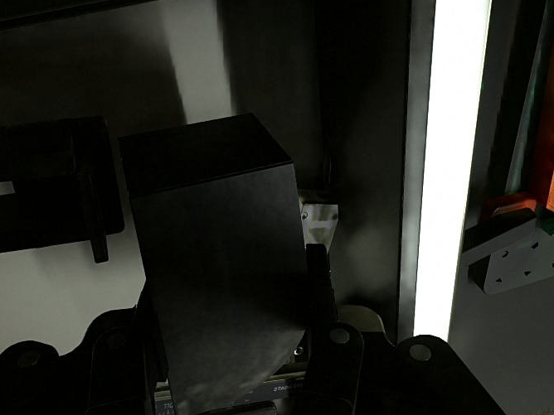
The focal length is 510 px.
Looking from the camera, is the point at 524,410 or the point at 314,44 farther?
the point at 524,410

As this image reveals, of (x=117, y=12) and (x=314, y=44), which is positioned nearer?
(x=117, y=12)

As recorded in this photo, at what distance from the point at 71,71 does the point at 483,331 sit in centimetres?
37.5

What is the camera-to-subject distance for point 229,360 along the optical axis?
0.156 m

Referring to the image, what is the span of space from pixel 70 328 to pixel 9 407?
115 millimetres

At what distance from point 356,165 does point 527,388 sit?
1.397 ft

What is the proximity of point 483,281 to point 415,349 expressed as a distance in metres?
0.269

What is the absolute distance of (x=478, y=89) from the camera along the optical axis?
131 millimetres

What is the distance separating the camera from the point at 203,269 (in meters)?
0.135

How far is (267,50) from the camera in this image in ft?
0.607

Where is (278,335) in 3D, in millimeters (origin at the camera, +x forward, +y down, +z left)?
(157, 39, 0)

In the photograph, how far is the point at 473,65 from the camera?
0.414ft

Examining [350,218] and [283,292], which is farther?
[350,218]

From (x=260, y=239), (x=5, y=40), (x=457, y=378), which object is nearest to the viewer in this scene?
(x=457, y=378)

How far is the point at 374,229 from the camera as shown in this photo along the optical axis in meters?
0.183

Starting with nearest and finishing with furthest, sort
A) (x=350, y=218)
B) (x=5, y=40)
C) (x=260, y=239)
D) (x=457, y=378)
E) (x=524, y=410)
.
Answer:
(x=457, y=378), (x=260, y=239), (x=5, y=40), (x=350, y=218), (x=524, y=410)

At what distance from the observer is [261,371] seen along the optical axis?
0.163 meters

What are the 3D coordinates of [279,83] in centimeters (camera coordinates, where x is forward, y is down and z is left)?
(19.3, -4.7, -0.1)

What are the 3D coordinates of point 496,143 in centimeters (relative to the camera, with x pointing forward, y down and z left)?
(31.2, -4.0, -13.6)

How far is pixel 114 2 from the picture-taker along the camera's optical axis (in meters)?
0.143

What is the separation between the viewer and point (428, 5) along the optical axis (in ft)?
0.382

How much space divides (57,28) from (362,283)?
14.5 cm
